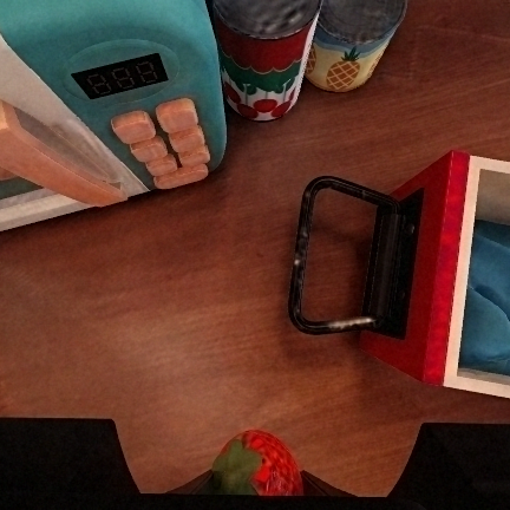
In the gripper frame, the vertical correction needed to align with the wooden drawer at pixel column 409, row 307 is 59 millimeters up.
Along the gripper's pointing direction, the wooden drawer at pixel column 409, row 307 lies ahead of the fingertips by 47 millimeters.
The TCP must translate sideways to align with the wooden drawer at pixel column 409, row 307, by 81 millimeters to the right.
